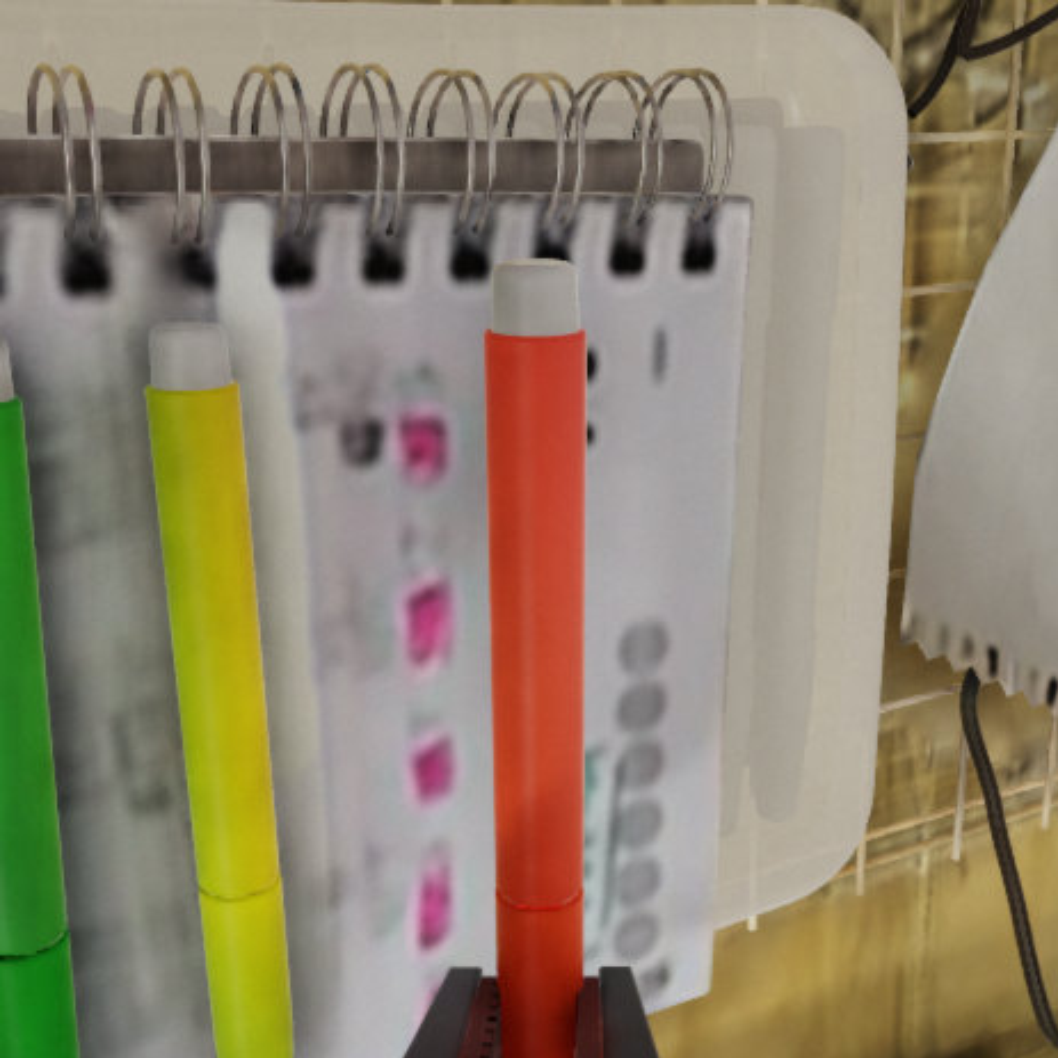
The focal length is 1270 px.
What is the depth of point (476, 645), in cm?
19.9
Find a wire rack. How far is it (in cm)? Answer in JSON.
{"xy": [848, 871], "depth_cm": 35.2}
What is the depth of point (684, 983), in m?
0.243
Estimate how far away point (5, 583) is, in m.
0.153
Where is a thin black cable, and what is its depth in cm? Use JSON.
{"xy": [958, 37], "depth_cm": 26.9}
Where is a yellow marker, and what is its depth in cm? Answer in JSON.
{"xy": [181, 387], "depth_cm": 15.7}
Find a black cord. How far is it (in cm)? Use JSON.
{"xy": [986, 773], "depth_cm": 34.3}
